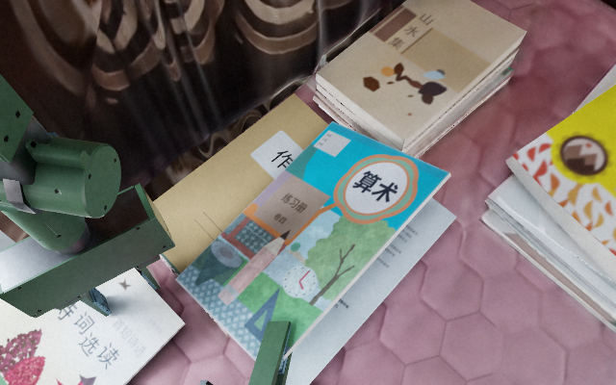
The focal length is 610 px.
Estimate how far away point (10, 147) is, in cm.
38.4
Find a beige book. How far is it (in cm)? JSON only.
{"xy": [466, 95], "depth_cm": 74.2}
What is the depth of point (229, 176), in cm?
75.3
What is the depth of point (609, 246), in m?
0.659
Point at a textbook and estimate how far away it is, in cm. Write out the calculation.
Position in the image: (376, 210)
Endpoints: (234, 339), (414, 156)
Apparent size = sqrt((414 - 234)**2 + (339 - 156)**2) = 257 px
Physical size ~ 26.5 cm
Depth = focal length * physical size / apparent size = 610 * 26.5 / 257 = 62.9 cm
